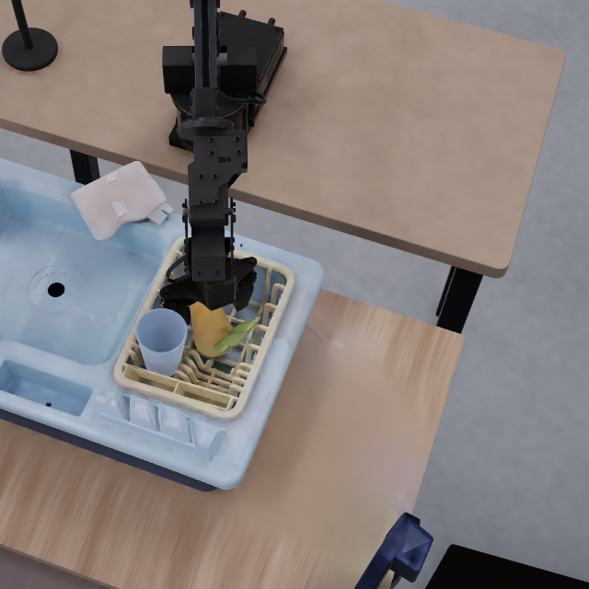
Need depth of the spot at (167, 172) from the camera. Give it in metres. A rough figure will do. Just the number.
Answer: 1.33
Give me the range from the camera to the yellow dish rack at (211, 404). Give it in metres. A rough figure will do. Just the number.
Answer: 1.04
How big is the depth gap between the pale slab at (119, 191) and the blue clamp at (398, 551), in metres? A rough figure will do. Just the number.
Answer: 0.16
